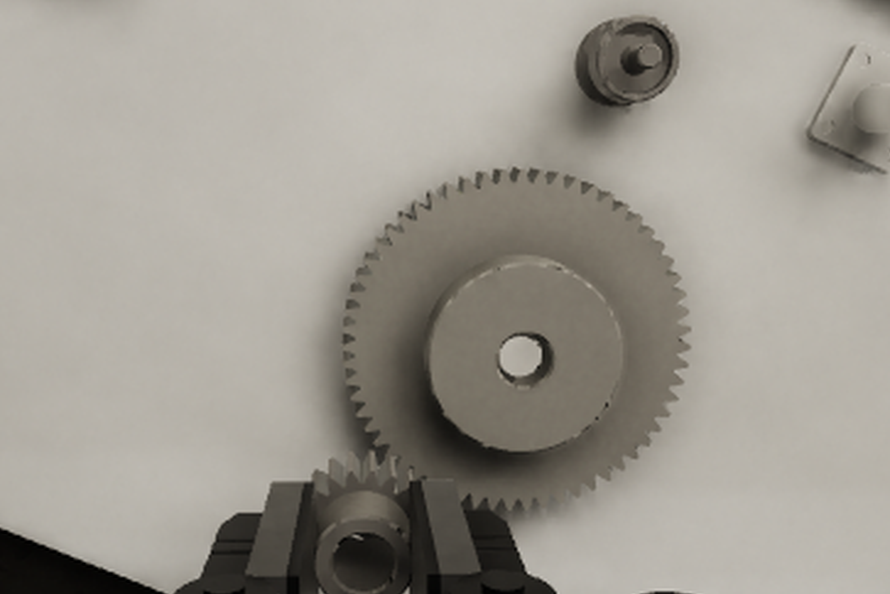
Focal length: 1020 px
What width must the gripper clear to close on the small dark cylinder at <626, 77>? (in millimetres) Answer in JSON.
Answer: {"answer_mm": 18}
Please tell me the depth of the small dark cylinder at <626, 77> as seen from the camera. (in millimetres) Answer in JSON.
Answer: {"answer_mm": 169}
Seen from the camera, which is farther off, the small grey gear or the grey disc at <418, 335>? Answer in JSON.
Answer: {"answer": "grey disc"}
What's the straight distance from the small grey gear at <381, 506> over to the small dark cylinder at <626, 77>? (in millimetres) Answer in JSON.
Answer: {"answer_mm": 82}
